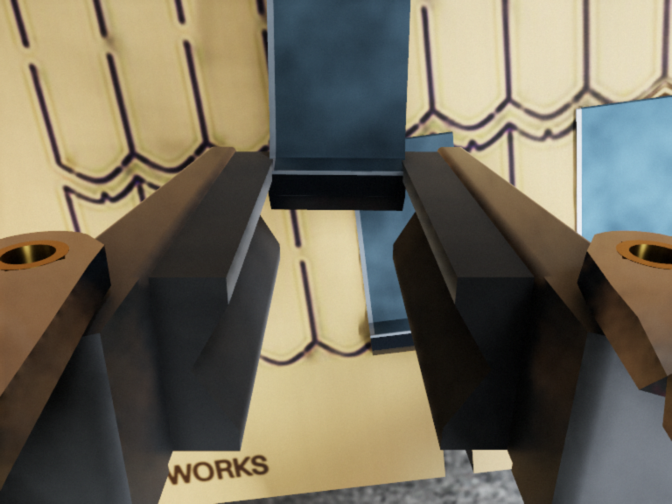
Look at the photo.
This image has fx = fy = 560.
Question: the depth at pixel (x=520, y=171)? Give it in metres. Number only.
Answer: 0.128

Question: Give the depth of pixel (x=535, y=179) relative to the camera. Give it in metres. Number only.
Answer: 0.129

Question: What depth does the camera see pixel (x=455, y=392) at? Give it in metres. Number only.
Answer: 0.063

